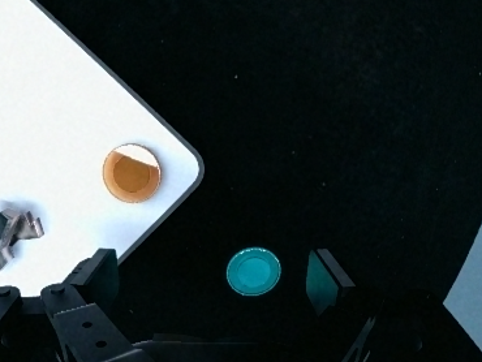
The point at (x=5, y=180) lies ahead of the gripper tips, along the gripper axis, by 1.3 inches.
For alignment with the point at (x=5, y=180), the direction of travel is left.
In the gripper's frame, the point at (x=5, y=180)'s up/down displacement from the approach line is 1.2 inches up.
